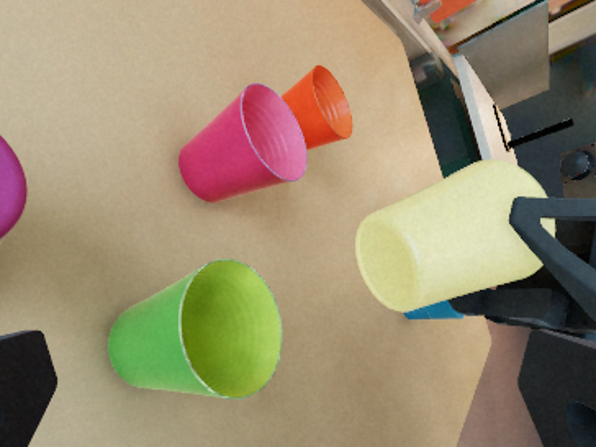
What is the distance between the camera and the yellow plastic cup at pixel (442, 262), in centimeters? 18.5 centimeters
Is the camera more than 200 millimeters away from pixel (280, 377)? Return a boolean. true
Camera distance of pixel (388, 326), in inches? 22.3 inches
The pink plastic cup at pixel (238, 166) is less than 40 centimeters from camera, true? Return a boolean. true
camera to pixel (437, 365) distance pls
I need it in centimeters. 68.8 centimeters
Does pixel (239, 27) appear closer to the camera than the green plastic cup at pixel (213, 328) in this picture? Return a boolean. false
